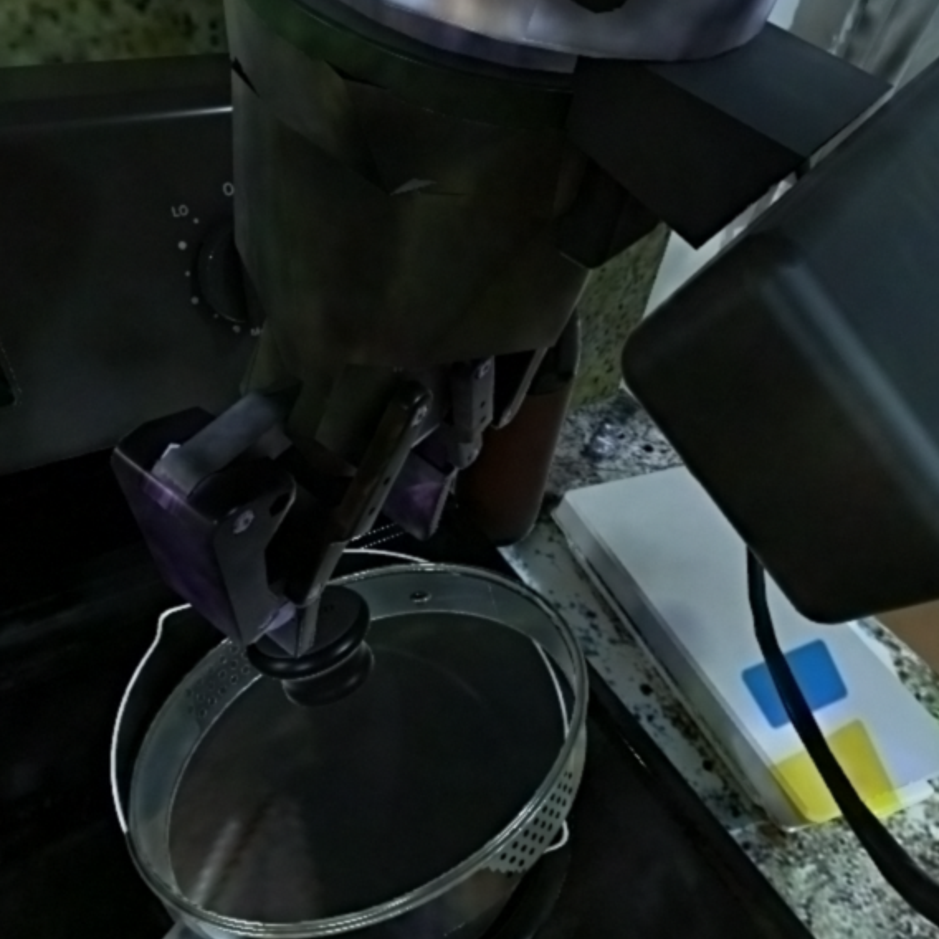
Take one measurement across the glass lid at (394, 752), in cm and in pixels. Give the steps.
Actual size ≈ 19.0 cm
Edge pixels: (149, 887), (581, 650)
Apparent size = √((581 − 149)² + (887 − 650)²) = 493 px
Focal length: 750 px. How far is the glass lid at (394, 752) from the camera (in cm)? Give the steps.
Distance = focal length × actual size ÷ apparent size = 750 × 19.0 ÷ 493 = 28.9 cm
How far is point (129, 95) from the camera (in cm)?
30.5
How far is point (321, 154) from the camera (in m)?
0.114
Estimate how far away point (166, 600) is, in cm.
49.0
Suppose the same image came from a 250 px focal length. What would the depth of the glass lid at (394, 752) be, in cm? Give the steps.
Distance = focal length × actual size ÷ apparent size = 250 × 19.0 ÷ 493 = 9.6 cm
